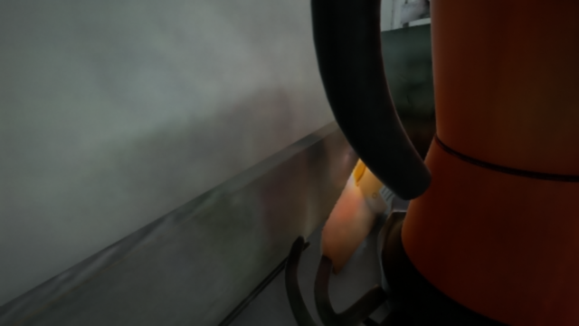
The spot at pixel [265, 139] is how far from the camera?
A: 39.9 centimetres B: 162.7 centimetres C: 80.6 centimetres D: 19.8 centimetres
D
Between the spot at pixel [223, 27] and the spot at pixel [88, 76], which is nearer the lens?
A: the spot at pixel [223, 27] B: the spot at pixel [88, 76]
B
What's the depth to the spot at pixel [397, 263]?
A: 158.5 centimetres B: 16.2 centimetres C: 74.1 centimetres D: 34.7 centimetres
B
